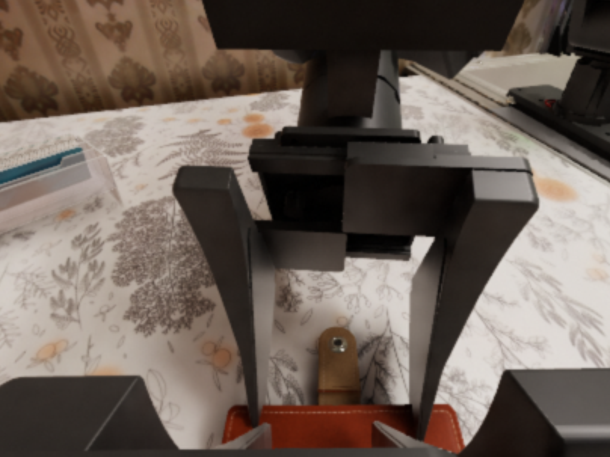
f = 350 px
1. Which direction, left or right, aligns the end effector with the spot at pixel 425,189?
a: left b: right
b
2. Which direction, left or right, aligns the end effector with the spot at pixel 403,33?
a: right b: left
a
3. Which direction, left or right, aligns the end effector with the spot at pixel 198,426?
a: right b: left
b
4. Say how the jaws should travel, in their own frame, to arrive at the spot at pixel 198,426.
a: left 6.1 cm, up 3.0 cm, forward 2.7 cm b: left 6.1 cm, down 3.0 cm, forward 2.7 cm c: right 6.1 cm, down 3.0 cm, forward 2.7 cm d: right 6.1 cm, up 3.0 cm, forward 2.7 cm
b
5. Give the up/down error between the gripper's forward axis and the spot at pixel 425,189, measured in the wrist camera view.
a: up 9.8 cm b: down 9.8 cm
a
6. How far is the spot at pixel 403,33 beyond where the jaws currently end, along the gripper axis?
1.0 cm
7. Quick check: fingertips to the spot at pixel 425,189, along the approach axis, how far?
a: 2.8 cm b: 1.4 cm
b
